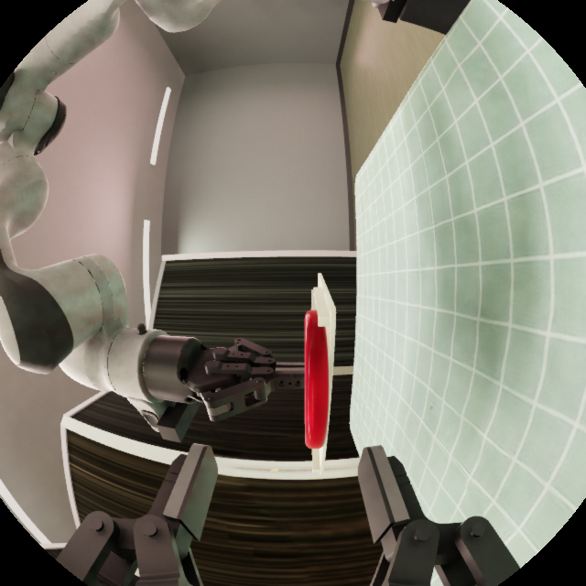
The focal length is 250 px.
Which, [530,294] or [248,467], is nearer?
[530,294]

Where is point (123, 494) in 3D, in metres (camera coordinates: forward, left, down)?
(0.457, 0.539, 0.641)

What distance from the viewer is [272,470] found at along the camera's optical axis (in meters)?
0.54

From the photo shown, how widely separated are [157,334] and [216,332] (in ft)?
3.44

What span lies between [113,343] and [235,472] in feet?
1.73

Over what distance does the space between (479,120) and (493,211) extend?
0.08 meters

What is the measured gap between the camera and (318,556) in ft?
1.38

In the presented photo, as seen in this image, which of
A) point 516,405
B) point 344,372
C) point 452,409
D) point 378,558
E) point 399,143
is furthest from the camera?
point 344,372

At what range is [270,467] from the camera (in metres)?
0.55

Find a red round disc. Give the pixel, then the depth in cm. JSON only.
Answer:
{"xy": [313, 406], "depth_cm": 11.7}

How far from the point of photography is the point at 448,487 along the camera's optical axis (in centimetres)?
16.3

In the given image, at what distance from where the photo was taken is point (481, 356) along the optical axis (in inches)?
6.44

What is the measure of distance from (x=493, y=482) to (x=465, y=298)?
170 millimetres

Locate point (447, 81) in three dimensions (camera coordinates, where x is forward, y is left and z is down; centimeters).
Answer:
(15.1, -15.9, -21.8)

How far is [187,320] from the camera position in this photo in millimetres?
1284

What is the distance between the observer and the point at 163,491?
5.8 cm

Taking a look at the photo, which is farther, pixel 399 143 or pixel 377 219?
pixel 377 219

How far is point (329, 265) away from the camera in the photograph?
4.601ft
